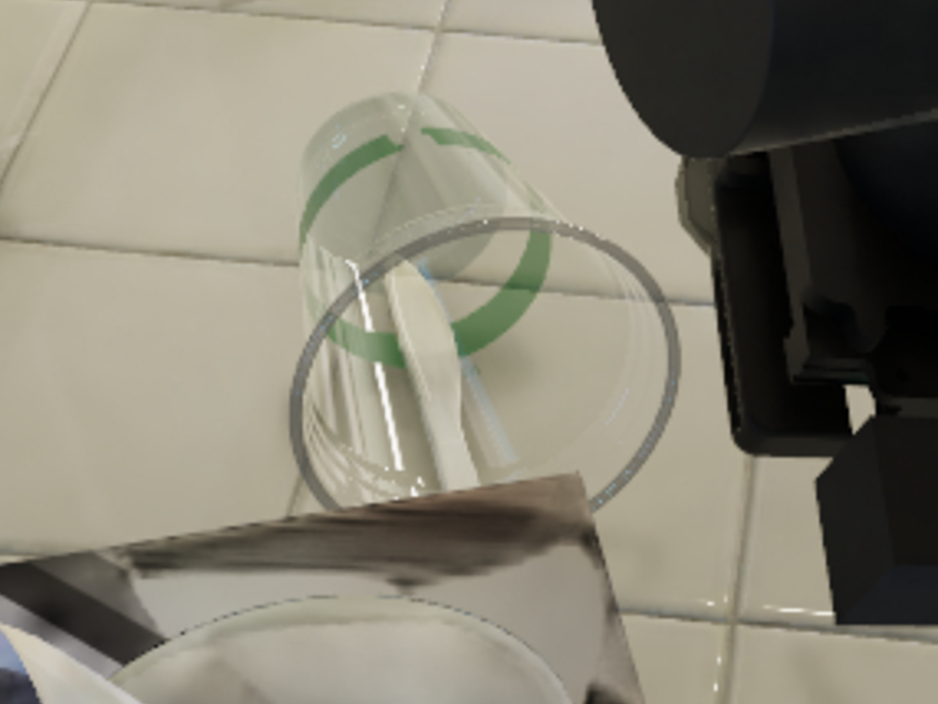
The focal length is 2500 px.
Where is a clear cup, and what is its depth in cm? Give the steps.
Location: (409, 179)
Opposite edges: (303, 300), (667, 304)
Apparent span = sqrt((667 - 303)**2 + (304 - 300)**2) = 364 px
Real span ~ 8.8 cm
Distance = focal length * real span / apparent span = 2500 * 8.8 / 364 = 60.4 cm
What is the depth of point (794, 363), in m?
0.443
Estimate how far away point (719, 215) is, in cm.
46.9
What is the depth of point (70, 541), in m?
0.614
